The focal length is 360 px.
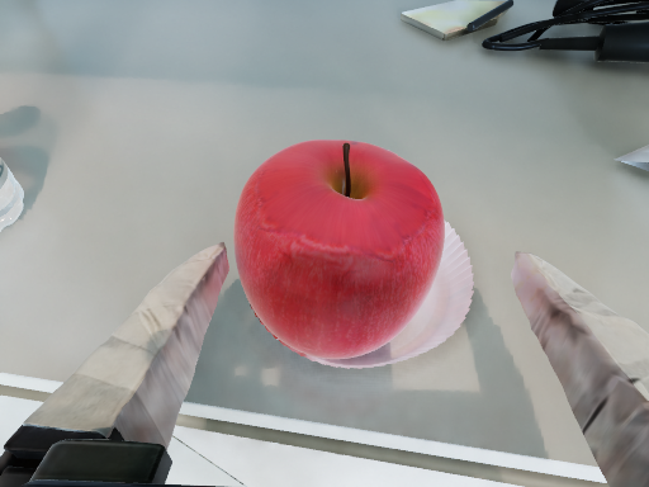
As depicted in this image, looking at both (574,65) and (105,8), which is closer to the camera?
(574,65)

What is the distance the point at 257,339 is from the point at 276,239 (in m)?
0.07

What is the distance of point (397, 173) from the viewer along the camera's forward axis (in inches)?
4.79

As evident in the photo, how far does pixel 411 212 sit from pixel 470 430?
88 millimetres

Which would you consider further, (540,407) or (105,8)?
(105,8)

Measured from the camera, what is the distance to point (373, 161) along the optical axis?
124 millimetres

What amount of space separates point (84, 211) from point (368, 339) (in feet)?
0.64

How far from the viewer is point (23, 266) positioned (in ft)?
0.63

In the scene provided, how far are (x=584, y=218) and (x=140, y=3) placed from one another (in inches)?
21.49

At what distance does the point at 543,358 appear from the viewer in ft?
0.50

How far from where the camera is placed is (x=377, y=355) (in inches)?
6.06

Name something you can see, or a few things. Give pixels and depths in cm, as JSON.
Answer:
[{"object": "red apple", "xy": [370, 237], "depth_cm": 10.4}]

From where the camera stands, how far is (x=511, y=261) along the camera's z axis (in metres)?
0.19

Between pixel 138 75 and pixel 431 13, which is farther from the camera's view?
pixel 431 13

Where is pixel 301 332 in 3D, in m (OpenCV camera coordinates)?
(-0.007, 0.028, 0.115)

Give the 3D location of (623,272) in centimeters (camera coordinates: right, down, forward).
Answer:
(14.8, 1.4, 18.0)

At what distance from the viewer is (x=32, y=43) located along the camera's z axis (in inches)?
15.16

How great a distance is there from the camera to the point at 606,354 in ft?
0.26
